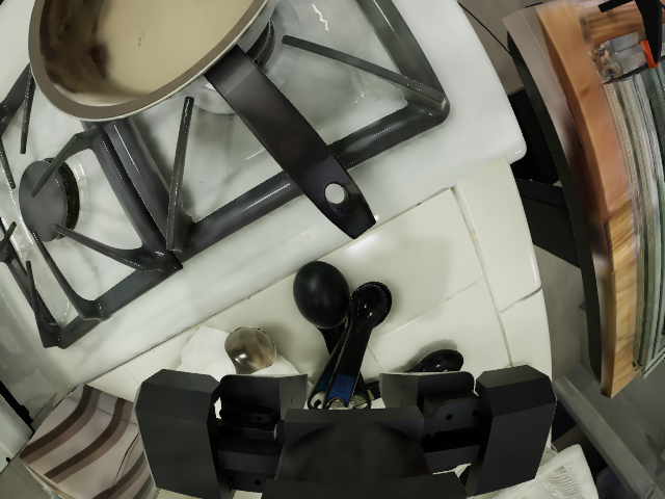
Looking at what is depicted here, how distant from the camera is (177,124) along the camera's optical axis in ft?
0.70

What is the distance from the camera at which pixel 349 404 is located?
0.24 metres

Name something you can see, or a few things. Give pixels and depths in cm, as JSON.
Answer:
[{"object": "burner grate", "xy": [182, 243], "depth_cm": 20.4}, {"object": "metal spoon", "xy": [258, 344], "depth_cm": 22.8}, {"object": "measuring spoons", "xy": [320, 306], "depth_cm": 20.7}, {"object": "cooking pot", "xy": [97, 67], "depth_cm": 14.1}]

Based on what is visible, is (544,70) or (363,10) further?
(544,70)

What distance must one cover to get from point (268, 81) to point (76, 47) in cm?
15.3

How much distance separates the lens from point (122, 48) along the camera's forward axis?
142mm

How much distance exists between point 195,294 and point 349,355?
5.08 inches

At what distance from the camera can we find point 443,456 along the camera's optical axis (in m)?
0.10

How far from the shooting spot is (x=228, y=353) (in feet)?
0.75

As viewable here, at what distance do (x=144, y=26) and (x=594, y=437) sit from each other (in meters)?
2.16

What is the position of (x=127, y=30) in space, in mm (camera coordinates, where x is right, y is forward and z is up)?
(-136, 138, 145)

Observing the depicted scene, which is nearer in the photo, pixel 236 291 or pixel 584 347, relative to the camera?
pixel 236 291

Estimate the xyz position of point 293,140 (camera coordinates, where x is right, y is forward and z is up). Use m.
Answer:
(-0.017, 0.127, 0.046)

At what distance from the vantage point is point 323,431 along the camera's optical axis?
90 mm

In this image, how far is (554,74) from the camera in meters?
0.21

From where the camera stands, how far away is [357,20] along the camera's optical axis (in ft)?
0.58

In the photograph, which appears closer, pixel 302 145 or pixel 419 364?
pixel 302 145

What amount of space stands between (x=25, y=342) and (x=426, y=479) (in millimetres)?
443
